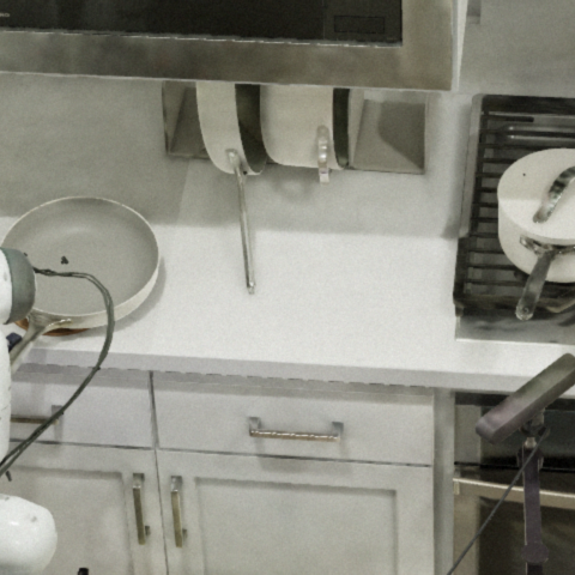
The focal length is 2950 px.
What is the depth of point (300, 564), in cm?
488.1
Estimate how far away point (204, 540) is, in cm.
487.3
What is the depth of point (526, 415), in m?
3.806
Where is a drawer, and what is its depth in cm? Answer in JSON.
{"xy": [204, 422], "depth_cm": 465.7}
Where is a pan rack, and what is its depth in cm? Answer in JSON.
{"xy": [406, 149], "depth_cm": 482.6}
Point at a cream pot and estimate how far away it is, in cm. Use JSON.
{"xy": [516, 241], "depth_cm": 448.1}
